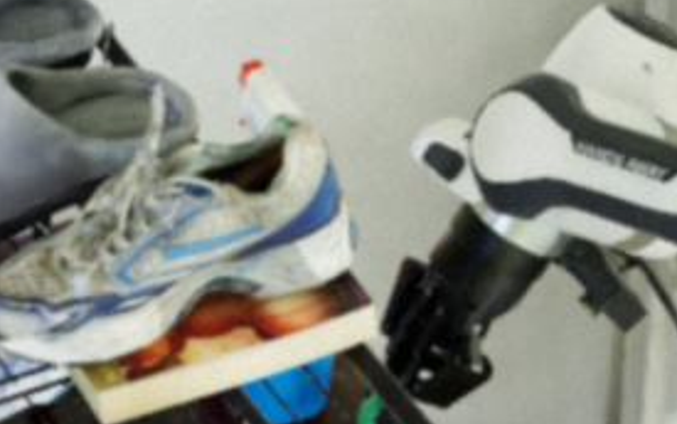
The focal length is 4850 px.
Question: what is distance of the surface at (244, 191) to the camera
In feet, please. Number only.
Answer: 10.7

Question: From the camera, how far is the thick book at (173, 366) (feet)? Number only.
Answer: 10.4

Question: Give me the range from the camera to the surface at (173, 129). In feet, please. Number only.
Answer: 10.9

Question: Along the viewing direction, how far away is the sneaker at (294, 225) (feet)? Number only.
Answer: 10.5

